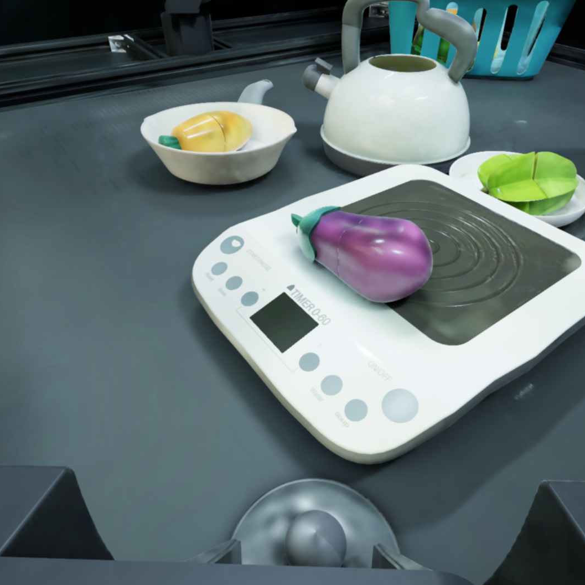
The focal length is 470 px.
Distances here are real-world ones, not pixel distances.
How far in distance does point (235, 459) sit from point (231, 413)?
22 millimetres

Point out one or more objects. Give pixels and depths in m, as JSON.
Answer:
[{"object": "purple eggplant", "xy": [383, 252], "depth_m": 0.192}]

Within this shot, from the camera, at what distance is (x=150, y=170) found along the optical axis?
38.9cm

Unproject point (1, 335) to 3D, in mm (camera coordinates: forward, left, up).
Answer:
(249, 150, -22)

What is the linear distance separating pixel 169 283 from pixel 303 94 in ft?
1.137

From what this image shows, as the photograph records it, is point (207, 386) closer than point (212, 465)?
No

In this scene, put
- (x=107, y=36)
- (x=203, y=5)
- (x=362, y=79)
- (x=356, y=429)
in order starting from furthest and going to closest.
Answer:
(x=203, y=5) → (x=107, y=36) → (x=362, y=79) → (x=356, y=429)

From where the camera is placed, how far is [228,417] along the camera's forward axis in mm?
208

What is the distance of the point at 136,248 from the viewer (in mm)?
305

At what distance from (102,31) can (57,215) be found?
20.35 inches

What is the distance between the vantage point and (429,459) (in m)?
0.192

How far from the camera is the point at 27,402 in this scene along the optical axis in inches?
8.53

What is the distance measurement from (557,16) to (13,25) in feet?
2.218

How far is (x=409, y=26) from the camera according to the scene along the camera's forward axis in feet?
1.762

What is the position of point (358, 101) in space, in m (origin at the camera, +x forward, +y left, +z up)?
(0.349, -0.050, 0.145)

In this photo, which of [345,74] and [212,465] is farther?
[345,74]

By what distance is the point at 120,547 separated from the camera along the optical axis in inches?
6.68

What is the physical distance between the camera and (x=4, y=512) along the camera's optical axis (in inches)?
1.77
